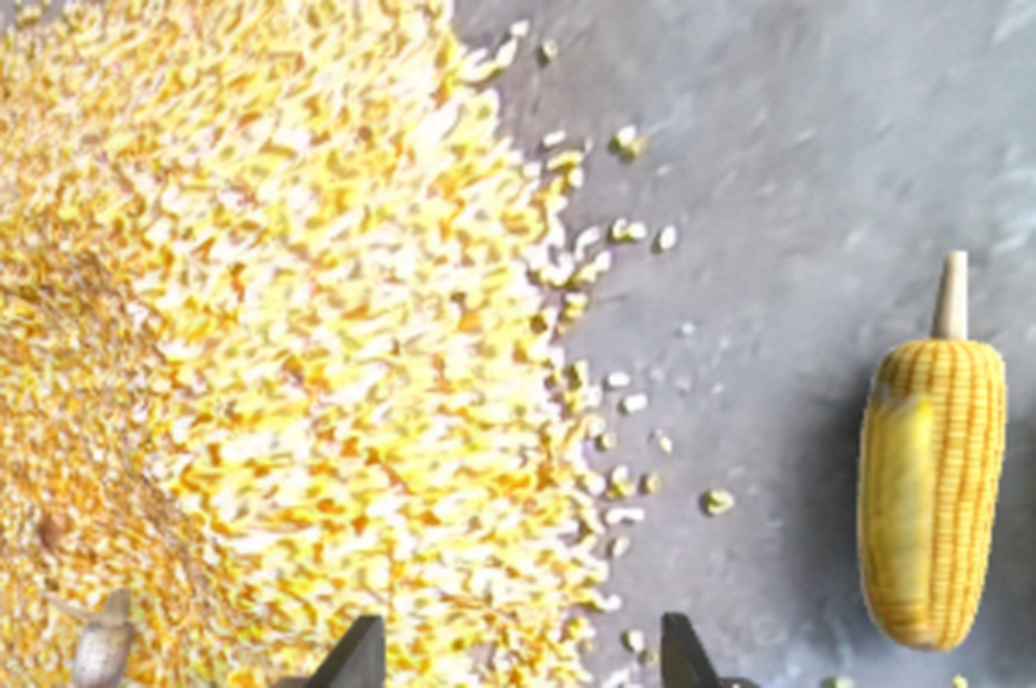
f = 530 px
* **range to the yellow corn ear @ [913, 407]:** 0.26 metres
